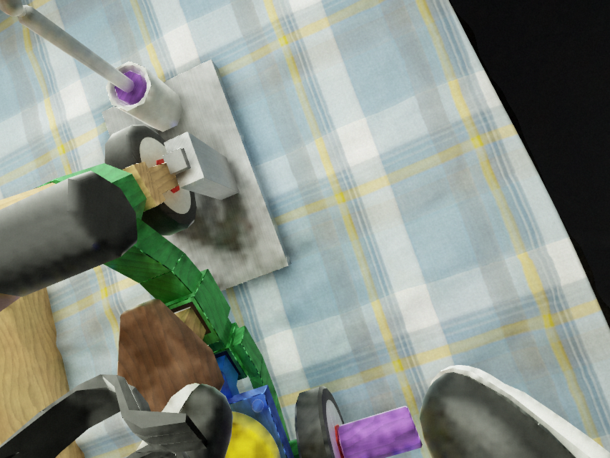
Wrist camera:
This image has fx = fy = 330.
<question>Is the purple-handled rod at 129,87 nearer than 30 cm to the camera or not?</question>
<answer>yes</answer>
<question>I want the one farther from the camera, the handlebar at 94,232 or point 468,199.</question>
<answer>point 468,199</answer>
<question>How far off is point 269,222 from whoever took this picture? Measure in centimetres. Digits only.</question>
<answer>20.5</answer>
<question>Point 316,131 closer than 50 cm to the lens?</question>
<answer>yes</answer>
